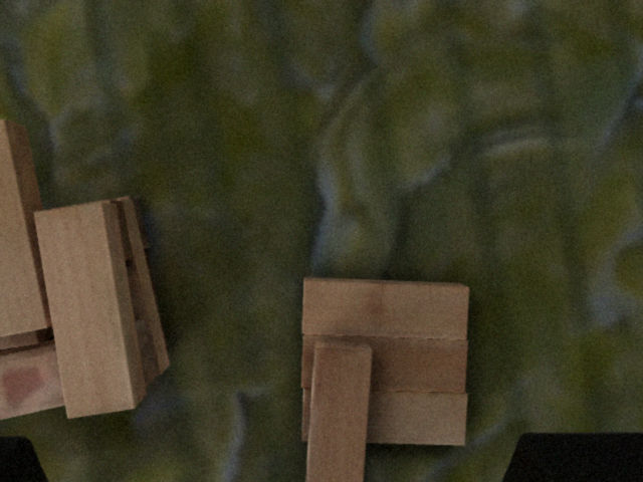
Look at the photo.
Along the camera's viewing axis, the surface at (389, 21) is twenty-five centimetres out.
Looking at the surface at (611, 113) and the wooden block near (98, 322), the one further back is the surface at (611, 113).
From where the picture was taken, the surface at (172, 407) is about twenty-five centimetres away.
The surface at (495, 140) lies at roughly twenty-five centimetres from the camera.
